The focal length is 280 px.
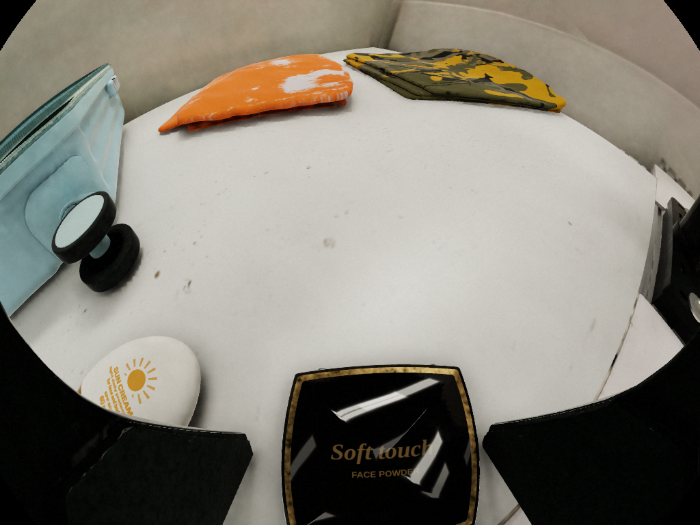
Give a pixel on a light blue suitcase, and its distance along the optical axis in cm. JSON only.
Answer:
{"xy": [65, 145], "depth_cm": 11.0}

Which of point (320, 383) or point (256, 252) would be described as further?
point (256, 252)

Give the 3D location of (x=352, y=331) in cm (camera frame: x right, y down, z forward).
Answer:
(0.1, 3.2, 12.7)

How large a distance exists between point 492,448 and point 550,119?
16.82 inches

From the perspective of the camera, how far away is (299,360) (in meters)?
0.119

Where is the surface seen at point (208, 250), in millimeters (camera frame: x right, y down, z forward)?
(-89, -8, 162)

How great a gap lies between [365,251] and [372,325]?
45 mm

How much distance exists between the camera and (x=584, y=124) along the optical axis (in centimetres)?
34.9

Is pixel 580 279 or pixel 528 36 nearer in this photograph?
pixel 580 279

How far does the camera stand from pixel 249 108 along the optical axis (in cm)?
26.5

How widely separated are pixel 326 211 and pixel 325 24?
2.237 ft

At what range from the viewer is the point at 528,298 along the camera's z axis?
13.1 cm

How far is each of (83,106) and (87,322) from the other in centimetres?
17.1

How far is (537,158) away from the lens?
0.222 meters

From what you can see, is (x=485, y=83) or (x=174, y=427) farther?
(x=485, y=83)

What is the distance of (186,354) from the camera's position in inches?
4.08

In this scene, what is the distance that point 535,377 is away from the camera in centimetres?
10.5

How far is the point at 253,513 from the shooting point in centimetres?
7.5
